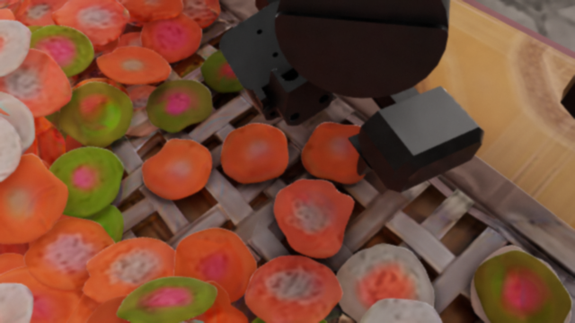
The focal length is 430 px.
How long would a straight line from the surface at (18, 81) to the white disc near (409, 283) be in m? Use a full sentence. The distance from the surface at (18, 81) to the white disc near (409, 283) is 0.353 meters.
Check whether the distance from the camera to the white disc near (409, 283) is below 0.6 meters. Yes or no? Yes.
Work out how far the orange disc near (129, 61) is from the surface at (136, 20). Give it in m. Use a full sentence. The 3D distance between the orange disc near (129, 61) and the surface at (136, 20) comes to 0.073 meters.
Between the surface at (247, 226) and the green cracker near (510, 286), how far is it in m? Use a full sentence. A straight line from the green cracker near (510, 286) to the surface at (247, 226) would be 0.199 meters long.
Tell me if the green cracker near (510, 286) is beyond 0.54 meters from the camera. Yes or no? No.
